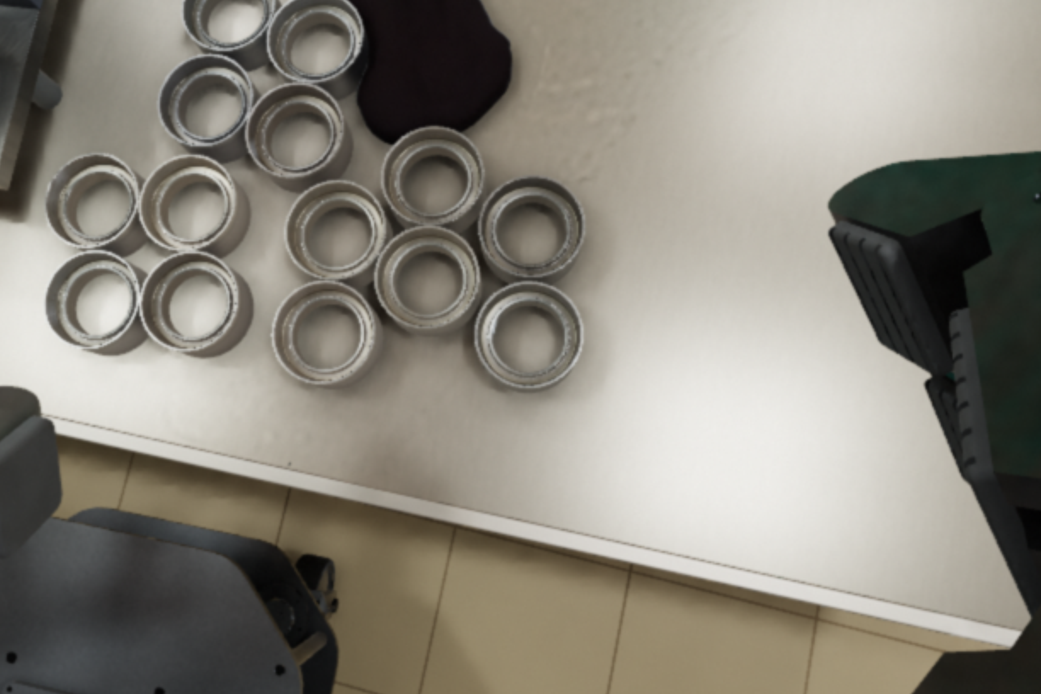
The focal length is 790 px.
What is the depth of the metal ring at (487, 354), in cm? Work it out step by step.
Real size ≈ 7.3 cm
Edges: (529, 281), (529, 392)
Size in pixels = 392 - 281 = 111 px
Distance from the camera = focal length · real size / size in pixels = 790 · 7.3 / 111 = 52.0 cm
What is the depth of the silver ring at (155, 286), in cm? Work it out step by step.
Real size ≈ 7.6 cm
Edges: (149, 275), (243, 337)
Size in pixels = √((243 - 149)² + (337 - 275)²) = 113 px
Distance from the camera = focal length · real size / size in pixels = 790 · 7.6 / 113 = 53.1 cm
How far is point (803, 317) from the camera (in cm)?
52.7
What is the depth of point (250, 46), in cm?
57.0
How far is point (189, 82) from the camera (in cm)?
57.5
